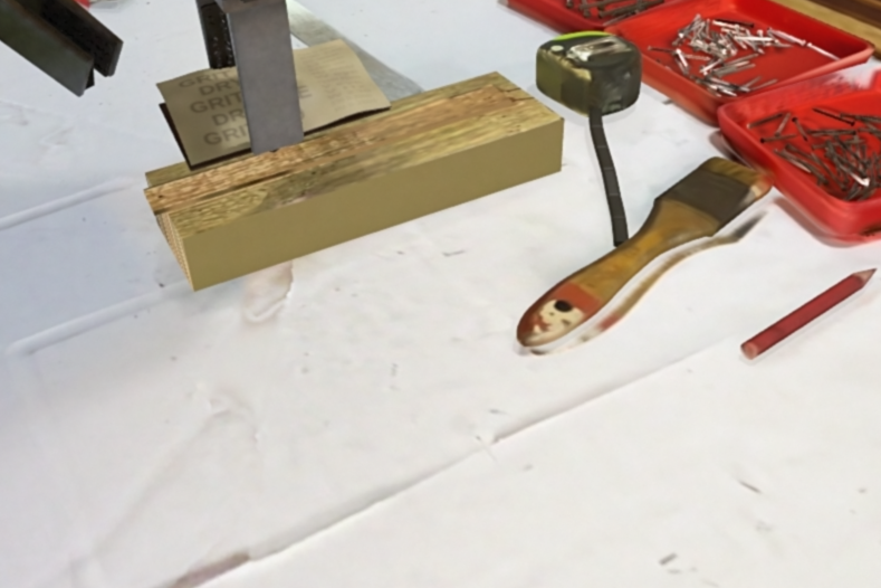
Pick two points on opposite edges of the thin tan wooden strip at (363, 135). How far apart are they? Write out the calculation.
Actual size ≈ 20.7 cm
Opposite edges: (148, 202), (502, 93)
Size in the image = √((502 − 148)² + (202 − 93)²) = 370 px
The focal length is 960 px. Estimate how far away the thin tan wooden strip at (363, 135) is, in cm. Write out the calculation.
Depth = focal length × actual size ÷ size in the image = 960 × 20.7 ÷ 370 = 53.7 cm
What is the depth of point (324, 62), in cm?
50.4
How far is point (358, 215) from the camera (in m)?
0.504
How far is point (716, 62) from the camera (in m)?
0.604
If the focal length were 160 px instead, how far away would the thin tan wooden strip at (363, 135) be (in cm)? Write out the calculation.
Depth = focal length × actual size ÷ size in the image = 160 × 20.7 ÷ 370 = 9.0 cm
